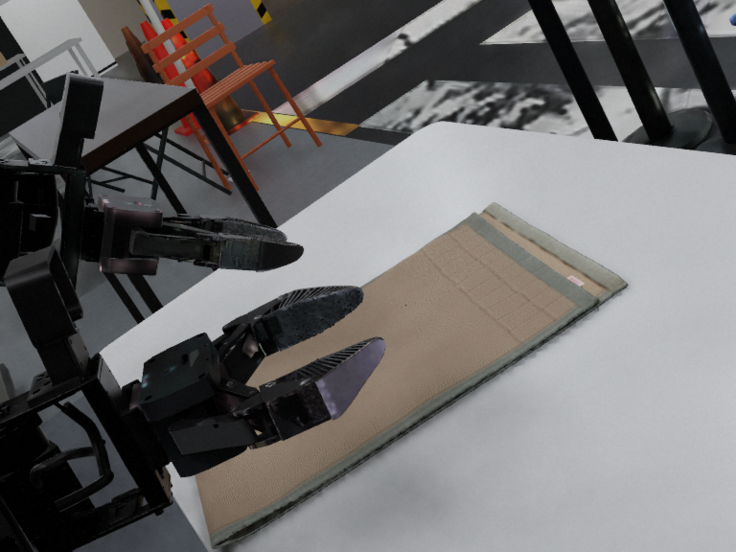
Estimate, in the real 3D scene, the distance from point (507, 145) to point (490, 323). I need it in inches.
18.2 inches
Is point (39, 190) nearer to the point the photo was taken from than point (419, 225)? Yes or no?
yes
If I'm looking through this camera, how far away is point (490, 323) (inches)?
41.0 inches
For this image, is point (590, 144) less than 32 inches away from the camera? Yes or no?
no
Give me the depth of point (79, 484). I need it in inches.
28.5 inches
Find the depth of point (168, 467). I need it in inches.
45.5 inches
